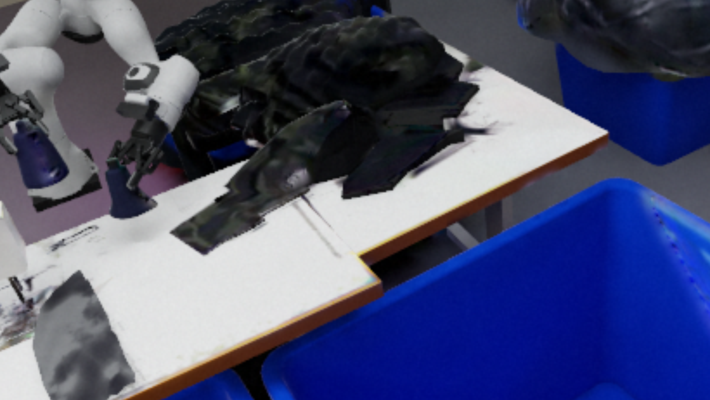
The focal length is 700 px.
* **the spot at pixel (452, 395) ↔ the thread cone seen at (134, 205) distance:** 0.91 metres
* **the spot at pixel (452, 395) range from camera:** 1.78 metres
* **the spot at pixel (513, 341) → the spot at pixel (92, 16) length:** 1.41 metres
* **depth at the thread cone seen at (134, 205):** 1.58 metres
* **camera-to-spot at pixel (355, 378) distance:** 1.60 metres
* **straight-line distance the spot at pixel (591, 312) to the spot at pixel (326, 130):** 0.88 metres
